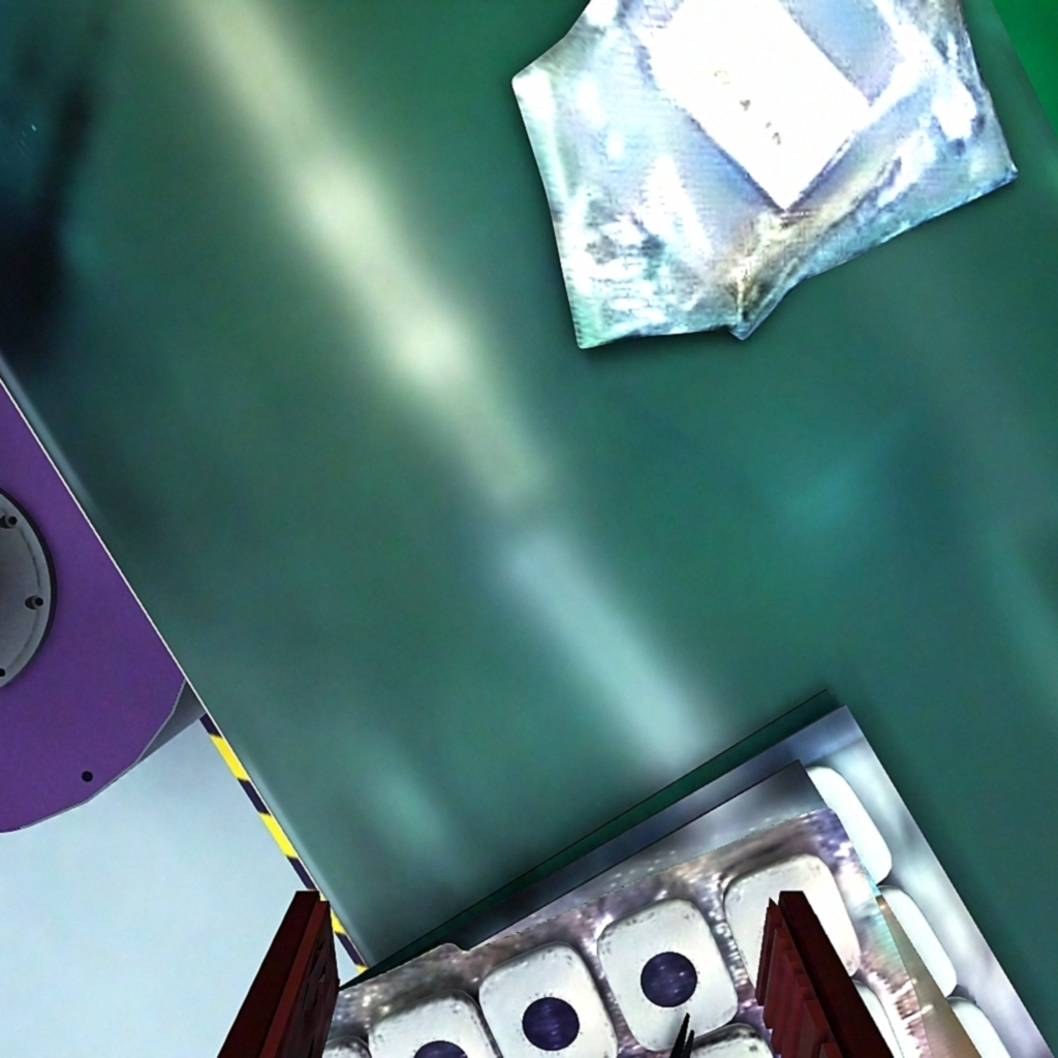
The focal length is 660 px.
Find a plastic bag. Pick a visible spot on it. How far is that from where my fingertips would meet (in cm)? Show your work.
Where the fingertips would meet: pixel (549, 943), depth ≈ 11.6 cm
Plastic bag: pixel (869, 149), depth ≈ 21.6 cm
Forward = object depth - fingertip depth = 21.6 - 11.6 = 10.0 cm
Right of the fingertips ≈ 10.7 cm
Down from the fingertips ≈ -19.6 cm
Total distance = √(forward² + right² + down²) = √(10.0² + 10.7² + (-19.6)²) = 24.5 cm
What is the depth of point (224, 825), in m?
1.055
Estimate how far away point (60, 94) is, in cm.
22.1
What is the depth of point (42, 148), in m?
0.222
